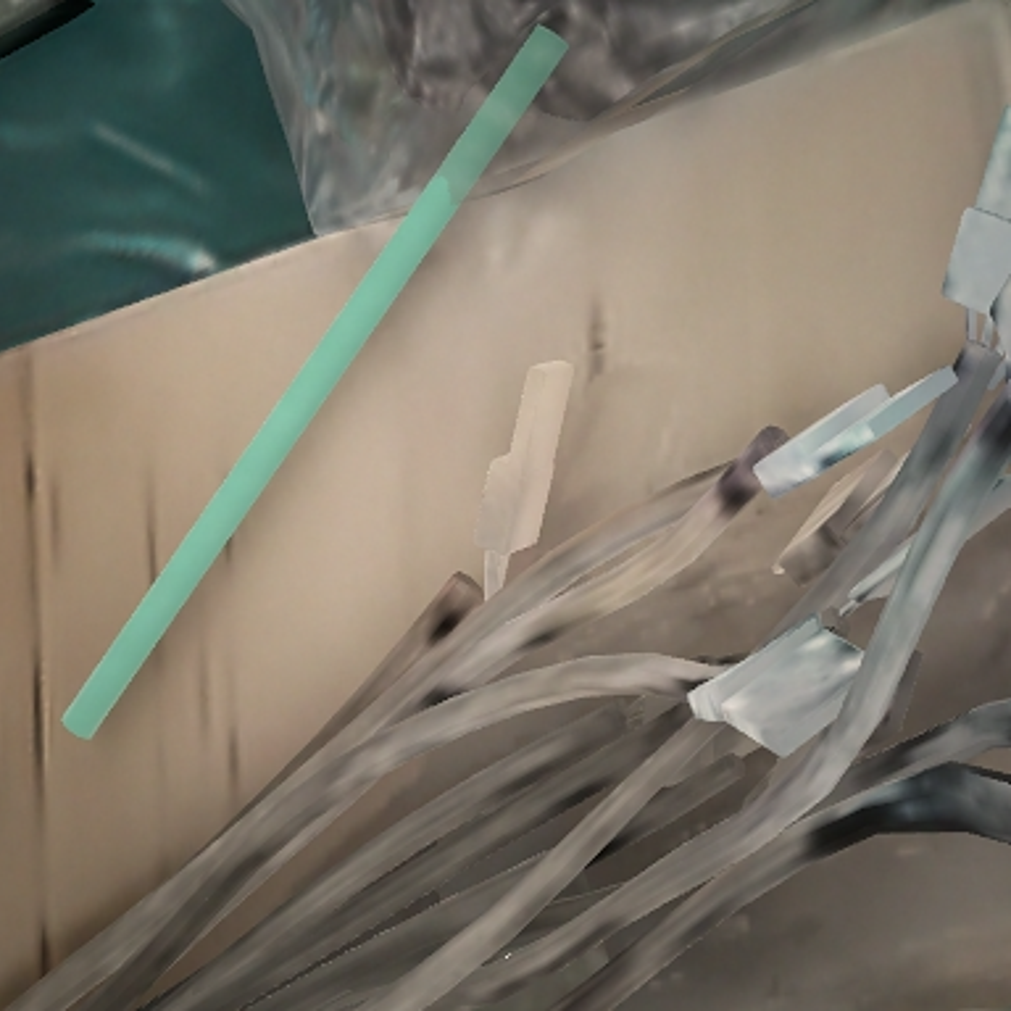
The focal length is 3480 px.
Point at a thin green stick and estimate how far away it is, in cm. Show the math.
Position in the image: (143, 620)
Endpoints: (73, 732), (447, 189)
Apparent span = √((447 − 73)² + (732 − 189)²) = 659 px
Real span ≈ 7.7 cm
Distance from the camera = focal length × real span ÷ apparent span = 3480 × 7.7 ÷ 659 = 40.7 cm
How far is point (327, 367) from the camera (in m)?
0.385
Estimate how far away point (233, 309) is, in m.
0.403
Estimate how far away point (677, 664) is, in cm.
32.0
